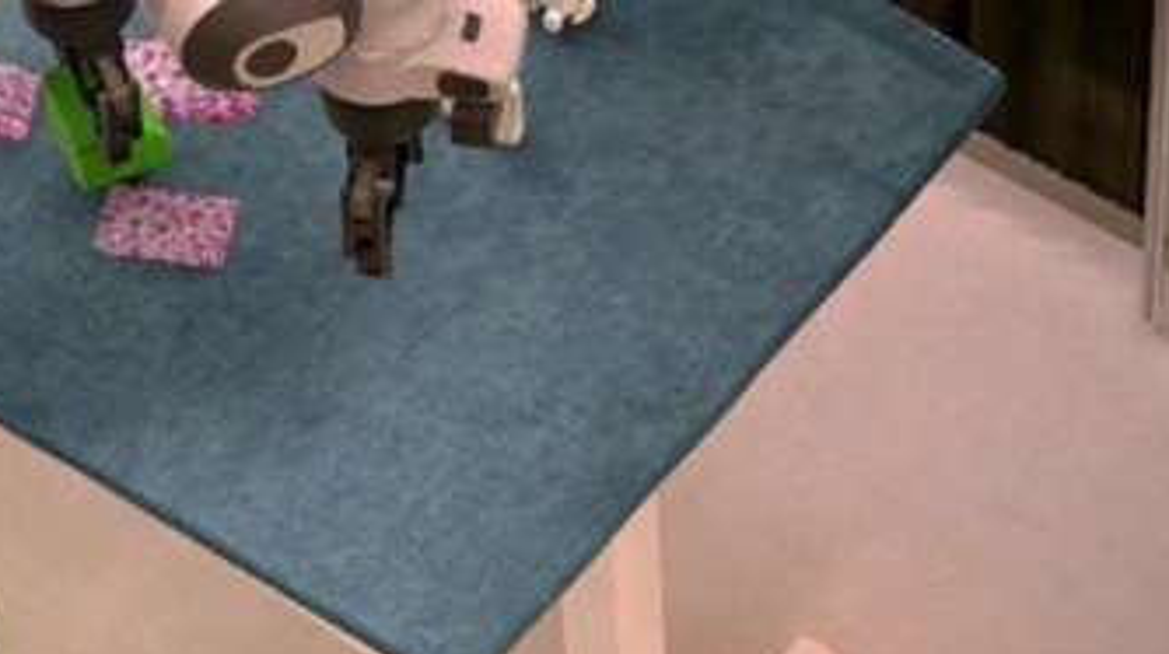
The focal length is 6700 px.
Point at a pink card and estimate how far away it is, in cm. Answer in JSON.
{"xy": [208, 232], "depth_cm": 436.2}
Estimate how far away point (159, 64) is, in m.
4.446
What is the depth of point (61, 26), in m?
4.219
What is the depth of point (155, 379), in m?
4.302
